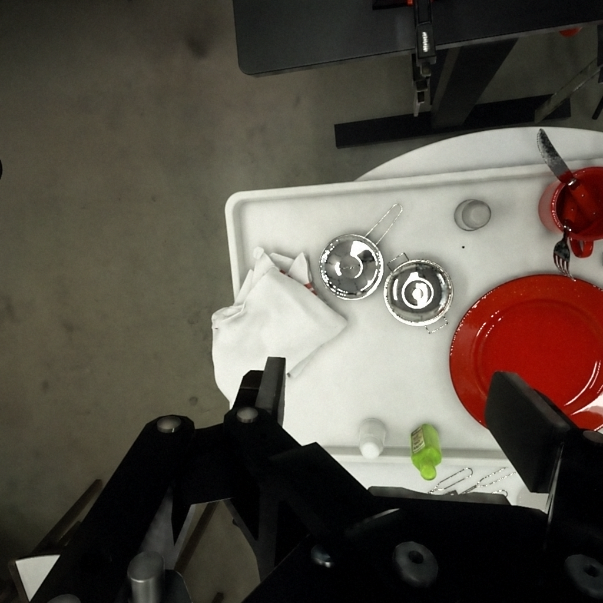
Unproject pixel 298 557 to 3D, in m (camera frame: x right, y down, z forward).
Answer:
(0.000, 0.044, 0.077)

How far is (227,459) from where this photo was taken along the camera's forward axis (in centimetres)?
11.0

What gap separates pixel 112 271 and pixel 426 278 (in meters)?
1.306

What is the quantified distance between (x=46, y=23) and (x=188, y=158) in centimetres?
66.4

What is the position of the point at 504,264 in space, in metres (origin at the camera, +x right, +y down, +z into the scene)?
(0.300, -0.054, 0.669)

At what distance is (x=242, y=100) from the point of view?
1.432 metres

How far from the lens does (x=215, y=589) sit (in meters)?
1.776

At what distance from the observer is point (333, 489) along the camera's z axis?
0.275 ft

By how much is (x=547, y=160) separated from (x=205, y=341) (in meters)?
1.279

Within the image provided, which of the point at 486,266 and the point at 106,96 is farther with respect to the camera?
the point at 106,96

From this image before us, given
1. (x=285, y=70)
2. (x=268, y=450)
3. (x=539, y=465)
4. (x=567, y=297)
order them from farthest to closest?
(x=567, y=297)
(x=285, y=70)
(x=539, y=465)
(x=268, y=450)

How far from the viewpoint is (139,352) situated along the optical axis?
1.663 m

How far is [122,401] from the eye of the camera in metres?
1.715

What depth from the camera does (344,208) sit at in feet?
2.304

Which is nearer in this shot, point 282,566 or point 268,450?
point 282,566

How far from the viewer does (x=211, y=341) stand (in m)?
1.597

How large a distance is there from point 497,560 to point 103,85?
1.772m

